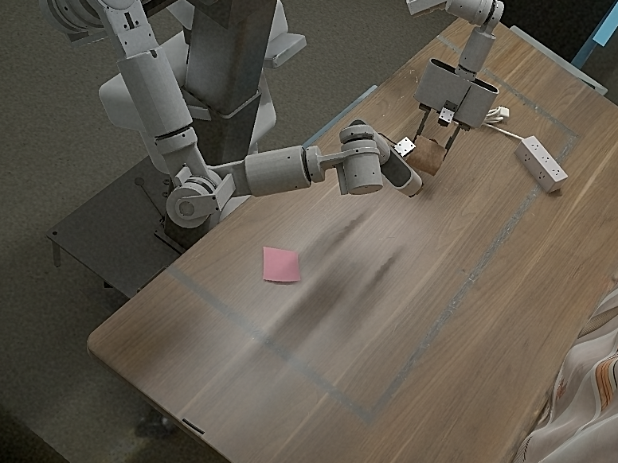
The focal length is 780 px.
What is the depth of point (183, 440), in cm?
220.8
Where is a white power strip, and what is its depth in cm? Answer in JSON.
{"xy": [539, 159], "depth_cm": 189.4}
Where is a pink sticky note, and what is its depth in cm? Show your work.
Pixel: (276, 259)
Opposite edges: (263, 263), (298, 264)
Apparent size = √((298 − 263)² + (264 − 263)²) = 35 px
Real size ≈ 7.0 cm
Depth = focal length × real size ÷ apparent size = 780 × 7.0 ÷ 35 = 156.0 cm
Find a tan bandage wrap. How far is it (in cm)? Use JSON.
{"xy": [427, 157], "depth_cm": 171.5}
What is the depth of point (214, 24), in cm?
156.0
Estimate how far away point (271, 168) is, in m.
1.27
